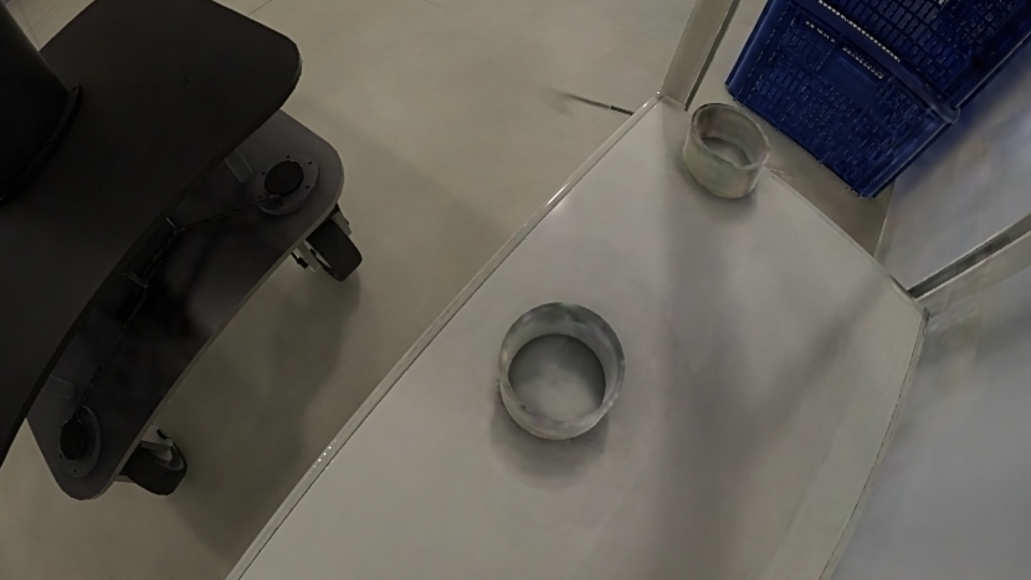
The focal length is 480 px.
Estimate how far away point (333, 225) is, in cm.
58.7
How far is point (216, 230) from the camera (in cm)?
47.2
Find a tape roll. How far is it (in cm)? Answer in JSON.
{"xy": [545, 427], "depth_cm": 30.6}
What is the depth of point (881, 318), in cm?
40.8
